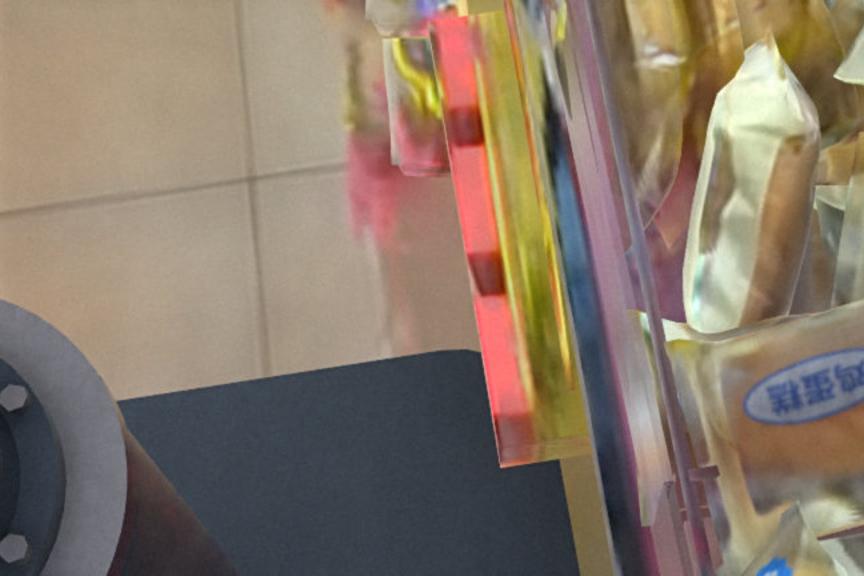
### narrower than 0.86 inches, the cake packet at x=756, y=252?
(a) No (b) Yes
a

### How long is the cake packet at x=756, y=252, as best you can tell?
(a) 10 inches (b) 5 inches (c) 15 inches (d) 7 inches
b

